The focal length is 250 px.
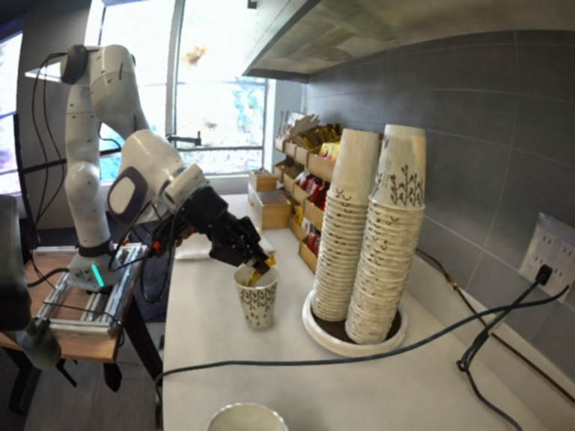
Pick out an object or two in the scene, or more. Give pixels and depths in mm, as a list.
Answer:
- cable (445,331): 234 mm

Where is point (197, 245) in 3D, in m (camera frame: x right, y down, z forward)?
(-0.292, 0.096, 0.765)

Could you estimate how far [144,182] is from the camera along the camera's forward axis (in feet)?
1.229

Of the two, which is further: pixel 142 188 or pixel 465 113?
pixel 465 113

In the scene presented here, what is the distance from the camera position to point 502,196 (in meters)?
0.344

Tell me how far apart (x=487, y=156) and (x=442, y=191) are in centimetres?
14.0

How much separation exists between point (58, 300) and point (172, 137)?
3.336 ft

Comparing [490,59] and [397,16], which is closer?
[490,59]

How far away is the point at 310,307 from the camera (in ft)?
1.626

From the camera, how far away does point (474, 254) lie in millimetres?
411

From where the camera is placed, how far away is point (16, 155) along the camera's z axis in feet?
1.911

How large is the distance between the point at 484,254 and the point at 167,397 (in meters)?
0.633

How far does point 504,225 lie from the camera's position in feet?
1.121

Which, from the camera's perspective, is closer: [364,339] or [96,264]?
[364,339]

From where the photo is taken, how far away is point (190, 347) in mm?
401

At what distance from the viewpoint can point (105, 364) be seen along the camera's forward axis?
1.486ft

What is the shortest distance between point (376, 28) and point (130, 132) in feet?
2.013

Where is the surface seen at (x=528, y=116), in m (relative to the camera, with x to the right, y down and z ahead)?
(0.419, -0.173, 0.262)
